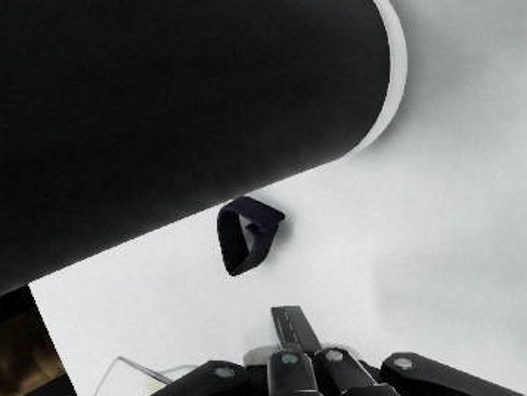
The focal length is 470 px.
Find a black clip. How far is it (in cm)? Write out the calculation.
Position in the image: (259, 212)
Edge pixels: (225, 269), (258, 201)
Size in pixels = sqrt((258 - 225)^2 + (269 - 201)^2) = 76 px
Actual size ≈ 3.4 cm
Depth = focal length * actual size / size in pixels = 470 * 3.4 / 76 = 21.0 cm
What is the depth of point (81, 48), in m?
0.060
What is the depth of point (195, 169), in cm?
8.6
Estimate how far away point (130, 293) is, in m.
0.317
